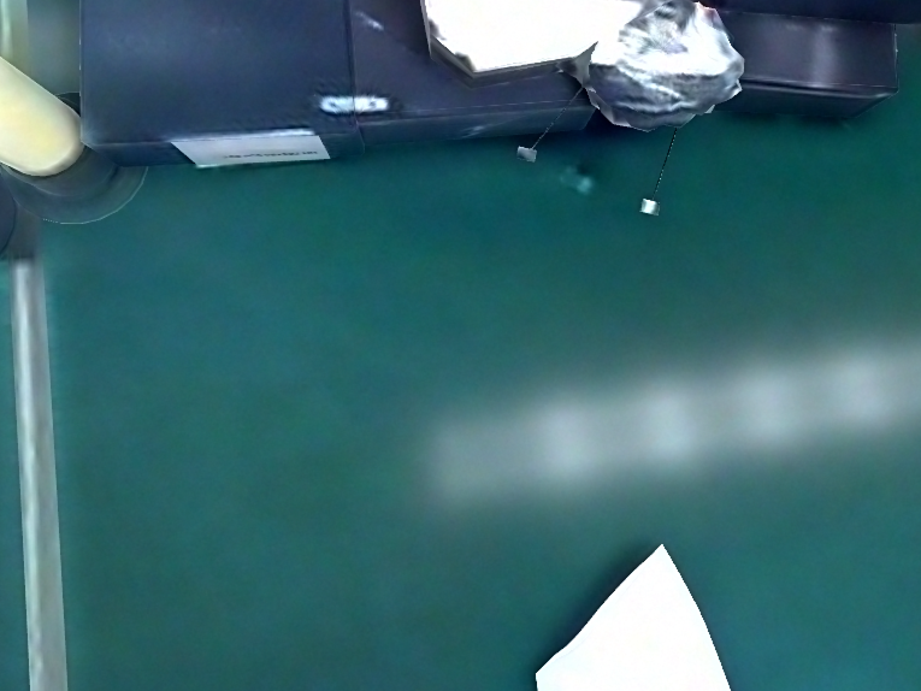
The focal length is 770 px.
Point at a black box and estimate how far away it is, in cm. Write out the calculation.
Location: (222, 52)
Opposite edges: (79, 25), (346, 20)
Size in pixels = sqrt((346 - 79)^2 + (25 - 20)^2) = 267 px
Real size ≈ 9.4 cm
Depth = focal length * real size / size in pixels = 770 * 9.4 / 267 = 27.1 cm
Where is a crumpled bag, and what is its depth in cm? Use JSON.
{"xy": [630, 84], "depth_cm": 28.8}
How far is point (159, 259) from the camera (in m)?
0.304
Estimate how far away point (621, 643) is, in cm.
28.7
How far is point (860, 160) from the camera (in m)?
0.360
